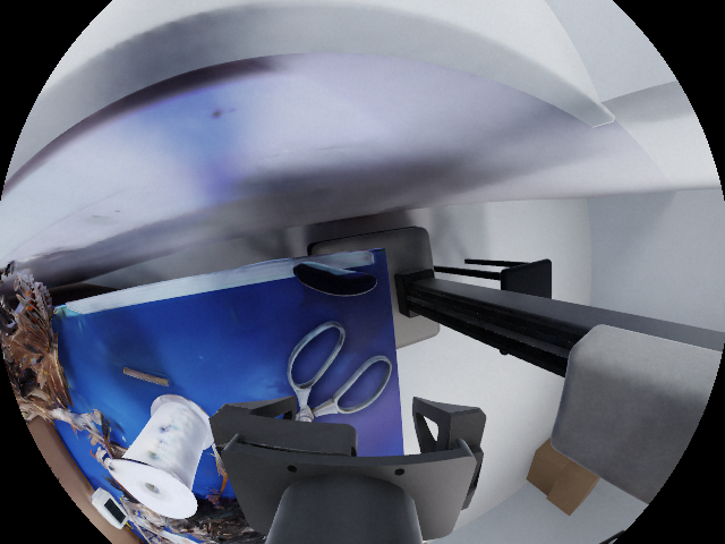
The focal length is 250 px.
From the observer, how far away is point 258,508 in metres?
0.07

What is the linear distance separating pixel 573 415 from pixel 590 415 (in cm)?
2.5

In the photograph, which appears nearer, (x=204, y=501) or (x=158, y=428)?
(x=158, y=428)

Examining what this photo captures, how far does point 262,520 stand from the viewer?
0.07 meters

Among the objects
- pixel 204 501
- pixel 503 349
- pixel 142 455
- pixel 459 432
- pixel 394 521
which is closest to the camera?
pixel 394 521

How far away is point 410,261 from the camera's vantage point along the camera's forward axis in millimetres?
958

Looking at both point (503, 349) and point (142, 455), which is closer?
point (142, 455)

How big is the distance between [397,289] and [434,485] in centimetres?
86.7

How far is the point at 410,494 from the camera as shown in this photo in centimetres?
7.3

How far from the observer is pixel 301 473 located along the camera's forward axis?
0.238ft

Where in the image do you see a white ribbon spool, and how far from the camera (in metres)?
(170,477), 0.121 metres

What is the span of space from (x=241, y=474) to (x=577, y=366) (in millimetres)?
302

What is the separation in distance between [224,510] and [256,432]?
1.161 ft

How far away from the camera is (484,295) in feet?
1.83

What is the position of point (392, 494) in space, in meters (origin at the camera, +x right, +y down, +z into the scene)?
(0.011, 0.079, 0.066)

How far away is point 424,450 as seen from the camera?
0.435 ft

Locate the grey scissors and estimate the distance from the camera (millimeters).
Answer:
[306,388], 259 millimeters

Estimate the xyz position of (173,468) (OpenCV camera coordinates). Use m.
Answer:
(-0.173, 0.180, 0.137)

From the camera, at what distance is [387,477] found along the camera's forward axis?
0.07 m
